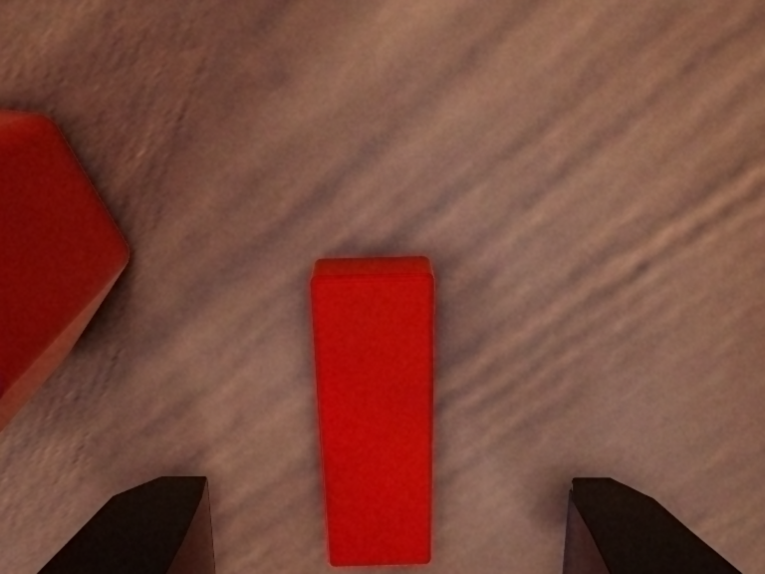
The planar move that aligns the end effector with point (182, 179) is 0.03 meters to the left and 0.05 meters up.
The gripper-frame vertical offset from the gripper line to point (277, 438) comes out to 0.01 meters up.
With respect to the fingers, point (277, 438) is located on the left.
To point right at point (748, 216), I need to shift 0.05 meters to the right and 0.05 meters up.
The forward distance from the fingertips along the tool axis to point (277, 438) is 0.01 meters.
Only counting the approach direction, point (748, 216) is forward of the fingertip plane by 0.01 meters.
